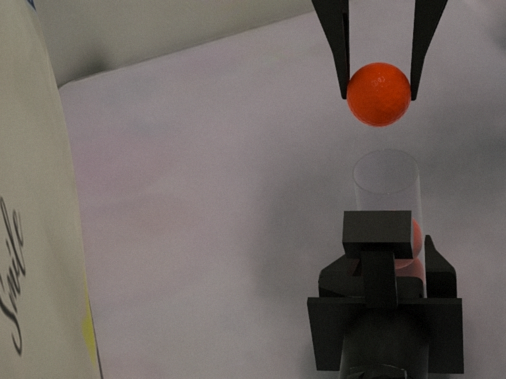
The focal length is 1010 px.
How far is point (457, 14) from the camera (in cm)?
104.9
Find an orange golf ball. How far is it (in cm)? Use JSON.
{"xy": [385, 95], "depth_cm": 65.7}
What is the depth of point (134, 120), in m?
1.011
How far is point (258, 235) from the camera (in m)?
0.865
